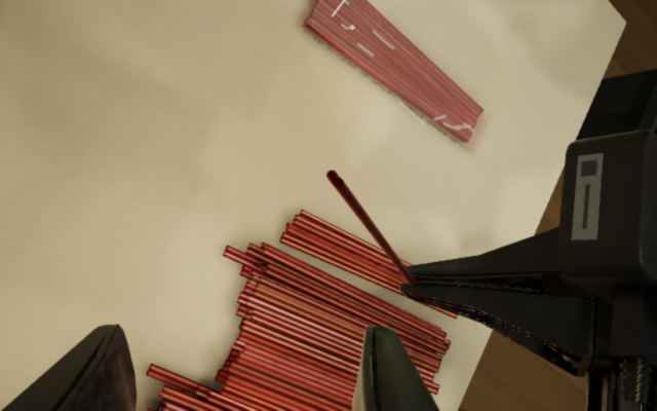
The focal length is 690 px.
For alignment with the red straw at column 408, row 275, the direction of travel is right.
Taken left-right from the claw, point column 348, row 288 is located 2.3 cm to the right.
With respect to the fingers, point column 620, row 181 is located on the right.
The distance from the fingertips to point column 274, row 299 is 25.8 cm.
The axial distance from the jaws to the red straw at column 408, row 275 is 13.6 cm.
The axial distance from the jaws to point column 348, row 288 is 21.1 cm.
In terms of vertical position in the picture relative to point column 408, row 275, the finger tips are further down.
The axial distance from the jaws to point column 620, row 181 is 8.9 cm.
